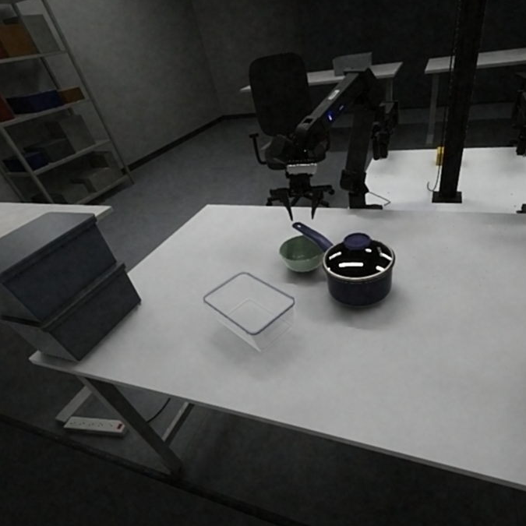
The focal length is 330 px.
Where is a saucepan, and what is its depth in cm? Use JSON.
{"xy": [370, 288], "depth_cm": 73.2}
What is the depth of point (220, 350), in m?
0.729
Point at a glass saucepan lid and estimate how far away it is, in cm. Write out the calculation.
Location: (351, 255)
Edge pixels: (347, 279), (369, 236)
Span in the image = sqrt((369 - 347)^2 + (279 - 236)^2) = 48 px
Physical span ≈ 11.1 cm
Depth = focal length * physical span / span in the image = 330 * 11.1 / 48 = 76.3 cm
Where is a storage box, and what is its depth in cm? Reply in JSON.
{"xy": [111, 293], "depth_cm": 80.9}
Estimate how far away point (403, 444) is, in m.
0.522
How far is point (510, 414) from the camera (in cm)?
53.6
